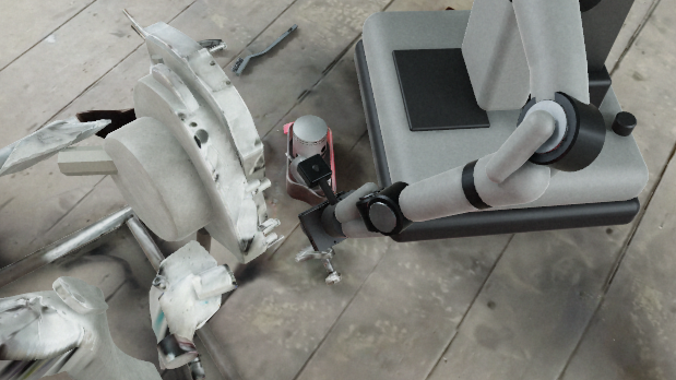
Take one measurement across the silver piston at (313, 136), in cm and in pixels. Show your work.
Real span ≈ 6.5 cm
Endpoints: (292, 136), (326, 136)
Span in the image = 326 - 292 = 34 px
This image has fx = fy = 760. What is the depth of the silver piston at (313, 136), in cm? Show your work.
Depth = focal length * real span / span in the image = 760 * 6.5 / 34 = 145.3 cm
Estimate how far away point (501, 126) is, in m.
1.383
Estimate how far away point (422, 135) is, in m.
1.346
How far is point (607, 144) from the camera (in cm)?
139.0
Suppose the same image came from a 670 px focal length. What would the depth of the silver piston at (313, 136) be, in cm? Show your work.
Depth = focal length * real span / span in the image = 670 * 6.5 / 34 = 128.1 cm
